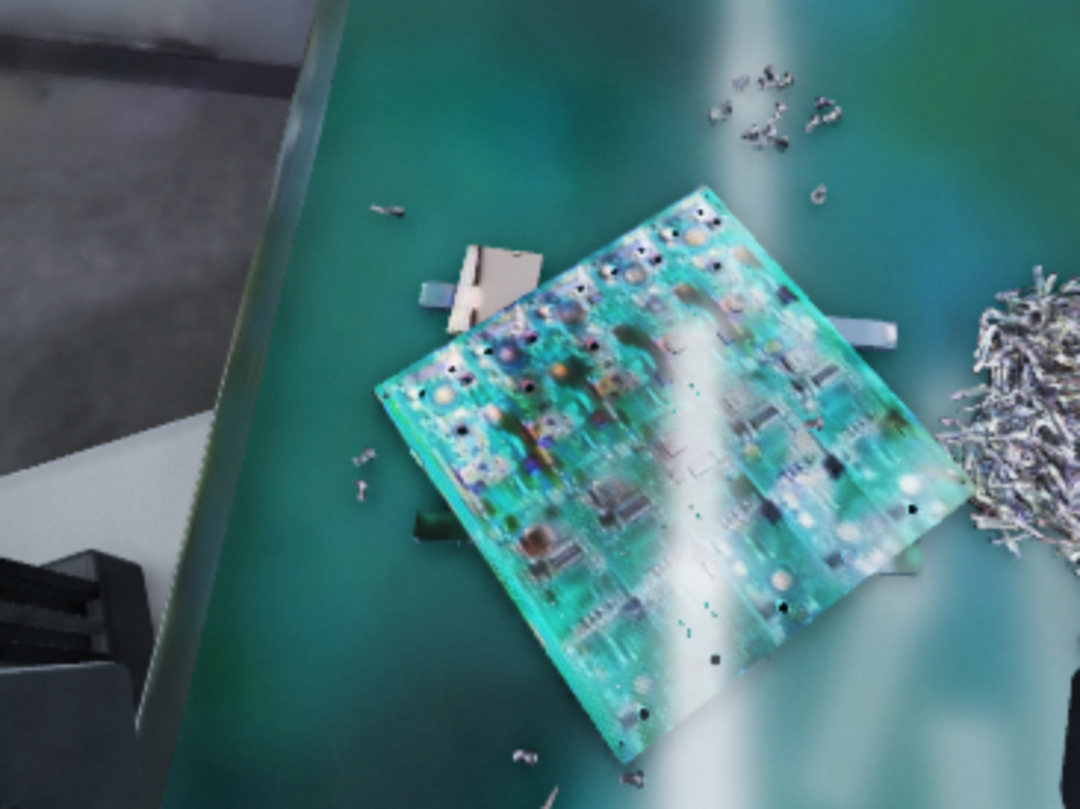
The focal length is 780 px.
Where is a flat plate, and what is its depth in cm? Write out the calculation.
Position in the image: (485, 267)
Opposite edges: (433, 310), (524, 253)
Span in the image = √((524 − 433)² + (310 − 253)²) = 107 px
Physical span ≈ 4.0 cm
Distance = focal length × physical span / span in the image = 780 × 4.0 / 107 = 29.2 cm
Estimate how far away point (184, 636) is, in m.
0.25
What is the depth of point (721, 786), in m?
0.23
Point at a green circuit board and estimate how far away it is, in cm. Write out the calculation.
Position in the image: (635, 529)
Opposite edges: (560, 274), (801, 628)
Span in the image = √((801 − 560)² + (628 − 274)²) = 428 px
Physical span ≈ 14.8 cm
Distance = focal length × physical span / span in the image = 780 × 14.8 / 428 = 27.0 cm
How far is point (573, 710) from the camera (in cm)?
24.2
